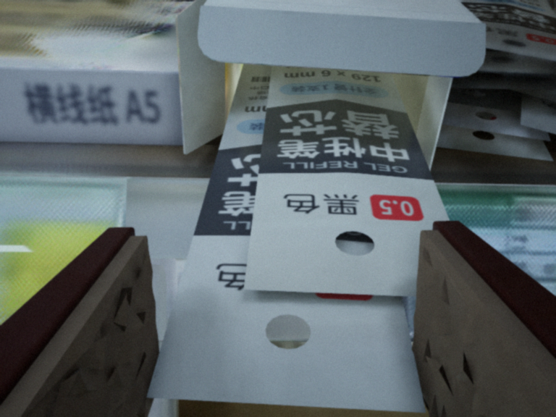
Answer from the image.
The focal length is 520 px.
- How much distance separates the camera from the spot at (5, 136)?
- 14.1 centimetres.
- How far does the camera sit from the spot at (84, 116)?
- 13.8 centimetres.
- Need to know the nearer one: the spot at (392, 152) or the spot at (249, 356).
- The spot at (249, 356).
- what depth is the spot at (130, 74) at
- 13.3 centimetres.
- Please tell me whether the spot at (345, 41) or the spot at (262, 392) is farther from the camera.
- The spot at (345, 41).
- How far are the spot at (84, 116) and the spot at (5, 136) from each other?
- 2.3 centimetres.
